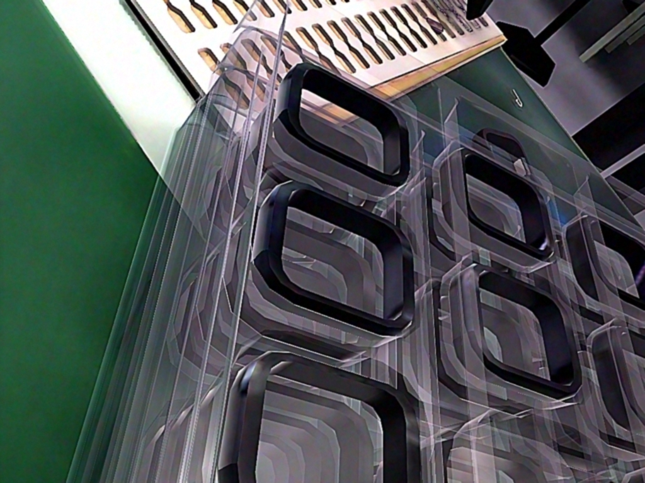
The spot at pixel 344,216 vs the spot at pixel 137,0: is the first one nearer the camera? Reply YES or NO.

YES

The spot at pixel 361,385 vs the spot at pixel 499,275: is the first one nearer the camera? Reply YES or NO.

YES

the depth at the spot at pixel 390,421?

16.0 cm

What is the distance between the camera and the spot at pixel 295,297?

15.7 cm

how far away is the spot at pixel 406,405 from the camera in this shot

15.8 cm

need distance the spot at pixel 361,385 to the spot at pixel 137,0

21.4 cm

